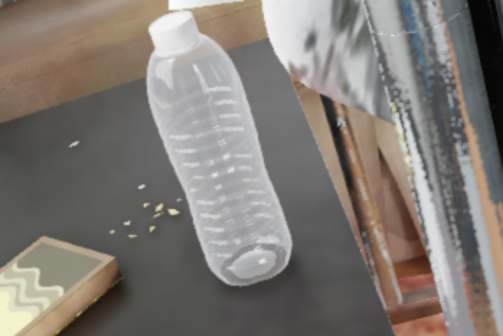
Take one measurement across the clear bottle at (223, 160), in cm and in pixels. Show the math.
True span ≈ 5.8 cm
Opposite edges: (177, 176), (260, 148)
Span in the image = sqrt((260 - 177)^2 + (176 - 148)^2) = 88 px
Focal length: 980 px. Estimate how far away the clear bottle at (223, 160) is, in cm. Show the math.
Distance = focal length * true span / span in the image = 980 * 5.8 / 88 = 64.6 cm
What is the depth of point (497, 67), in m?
0.281
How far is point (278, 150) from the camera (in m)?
0.833
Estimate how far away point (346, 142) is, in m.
1.019
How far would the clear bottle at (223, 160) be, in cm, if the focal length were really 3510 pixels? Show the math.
Distance = focal length * true span / span in the image = 3510 * 5.8 / 88 = 231.3 cm
